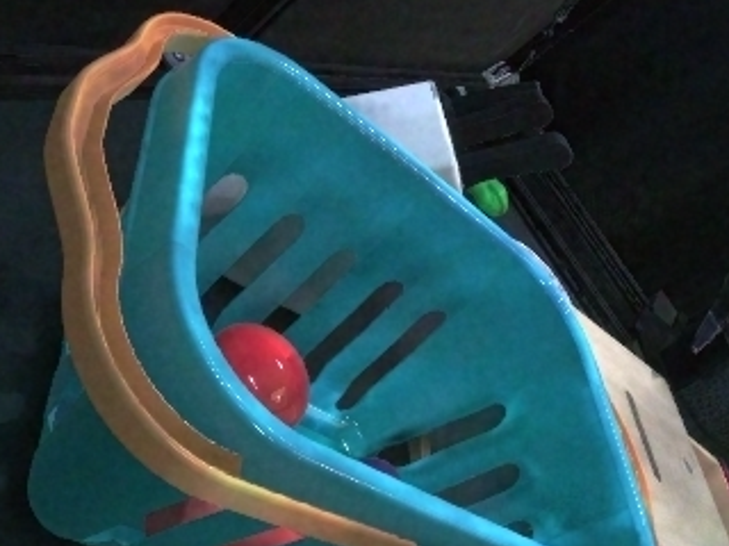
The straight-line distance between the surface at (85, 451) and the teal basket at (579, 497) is 8.2 inches.
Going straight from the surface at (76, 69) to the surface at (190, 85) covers 7.1 inches.
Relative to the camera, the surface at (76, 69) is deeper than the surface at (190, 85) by 6.0 inches.
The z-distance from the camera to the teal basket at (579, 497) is 13.9 inches.
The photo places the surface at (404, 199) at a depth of 14.3 inches.
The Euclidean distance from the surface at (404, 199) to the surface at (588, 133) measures 28.5 inches.
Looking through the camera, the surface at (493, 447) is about 15.5 inches away.
